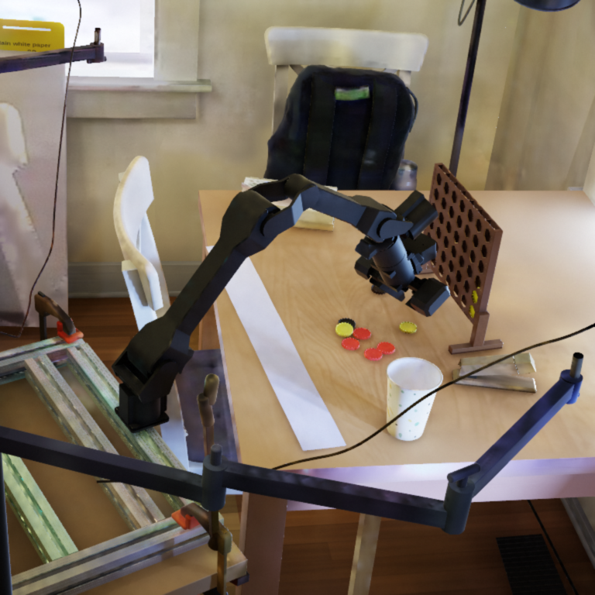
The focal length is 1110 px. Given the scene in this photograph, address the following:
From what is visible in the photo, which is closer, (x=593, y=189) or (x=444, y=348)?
(x=444, y=348)

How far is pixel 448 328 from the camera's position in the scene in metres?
2.053

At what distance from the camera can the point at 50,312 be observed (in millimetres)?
1876

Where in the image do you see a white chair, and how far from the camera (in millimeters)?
(148, 276), 1821 millimeters

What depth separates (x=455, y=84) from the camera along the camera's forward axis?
3.176 meters

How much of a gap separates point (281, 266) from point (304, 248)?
87 mm

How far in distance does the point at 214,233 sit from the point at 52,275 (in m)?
1.017

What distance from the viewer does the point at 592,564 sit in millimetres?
2602

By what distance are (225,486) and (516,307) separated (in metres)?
1.116

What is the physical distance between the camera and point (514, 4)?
306.8 centimetres

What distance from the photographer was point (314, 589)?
2.475 meters

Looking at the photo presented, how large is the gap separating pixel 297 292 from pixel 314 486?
1001mm

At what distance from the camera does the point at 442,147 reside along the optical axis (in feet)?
10.779

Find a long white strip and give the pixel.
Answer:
(324, 435)

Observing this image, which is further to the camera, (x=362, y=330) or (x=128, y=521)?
(x=362, y=330)

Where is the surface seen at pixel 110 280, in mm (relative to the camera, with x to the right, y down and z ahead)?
(-566, -53, 3349)

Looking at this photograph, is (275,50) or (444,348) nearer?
(444,348)

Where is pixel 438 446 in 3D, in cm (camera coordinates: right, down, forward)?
(22.6, 23.8, 176.8)

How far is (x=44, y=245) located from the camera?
3.098 m

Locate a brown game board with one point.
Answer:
(477, 251)
